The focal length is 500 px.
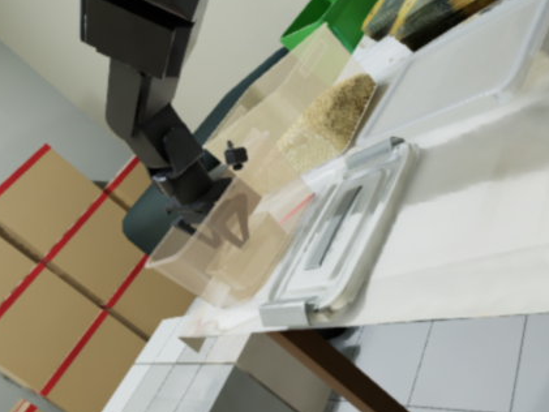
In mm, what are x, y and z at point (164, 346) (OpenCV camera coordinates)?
(-432, 551, 2033)

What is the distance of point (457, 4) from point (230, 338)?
1.217 metres

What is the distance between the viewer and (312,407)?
160.7cm

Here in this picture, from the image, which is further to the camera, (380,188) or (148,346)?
(148,346)

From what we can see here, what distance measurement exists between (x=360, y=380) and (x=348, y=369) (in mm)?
31

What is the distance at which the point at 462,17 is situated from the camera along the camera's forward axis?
78.1cm

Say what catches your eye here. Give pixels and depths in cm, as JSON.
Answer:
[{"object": "clear tub", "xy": [235, 266], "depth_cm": 65.2}, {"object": "white lid", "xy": [364, 188], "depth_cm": 61.1}]

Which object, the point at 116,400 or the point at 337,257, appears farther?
the point at 116,400

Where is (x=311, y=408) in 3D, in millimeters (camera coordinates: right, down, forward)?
(114, 626, 1604)

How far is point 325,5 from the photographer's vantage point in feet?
6.354

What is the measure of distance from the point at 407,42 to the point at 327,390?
1187 millimetres

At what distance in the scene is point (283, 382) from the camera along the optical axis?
157.1 centimetres

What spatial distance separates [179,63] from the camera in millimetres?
503

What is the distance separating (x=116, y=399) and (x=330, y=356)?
1448 millimetres

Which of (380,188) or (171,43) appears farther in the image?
(380,188)

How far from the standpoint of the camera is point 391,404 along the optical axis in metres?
0.919

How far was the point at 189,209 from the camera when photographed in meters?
0.672

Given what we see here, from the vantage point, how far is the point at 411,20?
83.4 cm
